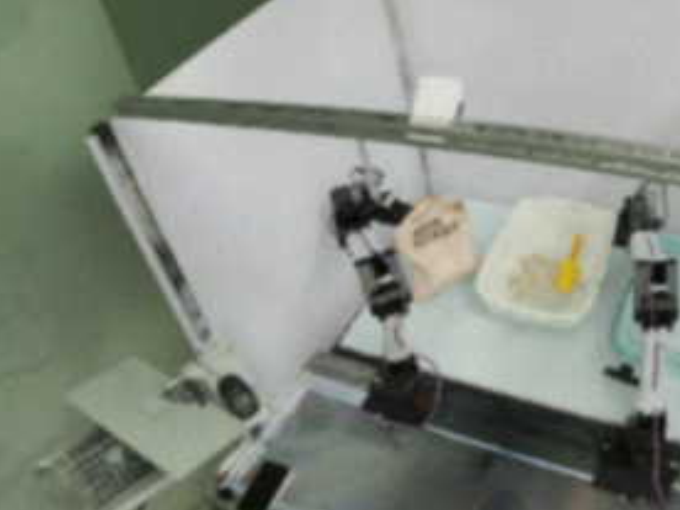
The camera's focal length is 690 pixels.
Prompt: What's the range from the camera to the spot at column 518, row 245? Measure in metres. Just the number.
Response: 2.05

Prompt: What's the range from the camera to the litter box at column 516, row 245? Measure in metres. Just the number.
Response: 2.05

Prompt: What's the range from the camera to the spot at column 321, row 390? Measure in metres. Just the number.
Response: 1.80

Prompt: What's the range from the camera to the spot at column 540, row 464? Measure in metres. Just the number.
Response: 1.49

Prompt: What's the range from the camera to the spot at column 323, row 466? Measure in metres. Just the number.
Response: 1.62

